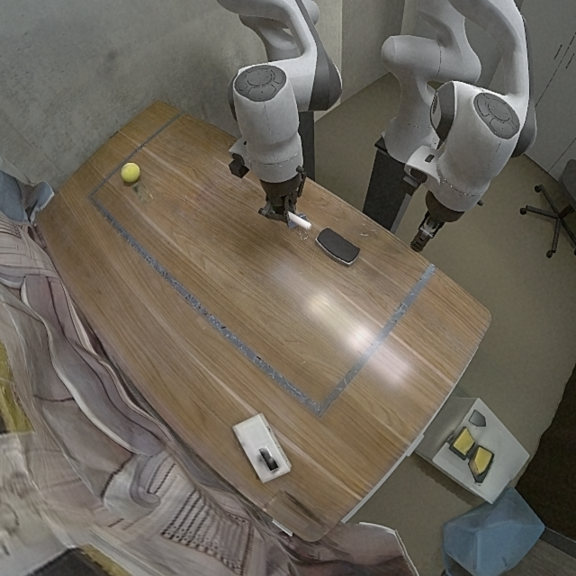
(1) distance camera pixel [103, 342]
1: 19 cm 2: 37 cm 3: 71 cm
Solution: 3
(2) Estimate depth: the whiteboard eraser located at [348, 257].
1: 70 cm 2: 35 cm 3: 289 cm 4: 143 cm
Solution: 1
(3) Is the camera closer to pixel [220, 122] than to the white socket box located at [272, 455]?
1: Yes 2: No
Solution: 2
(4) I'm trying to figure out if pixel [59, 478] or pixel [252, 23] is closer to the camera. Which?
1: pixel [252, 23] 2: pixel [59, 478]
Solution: 2
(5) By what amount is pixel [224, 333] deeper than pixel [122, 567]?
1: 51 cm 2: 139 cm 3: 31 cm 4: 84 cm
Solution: 1
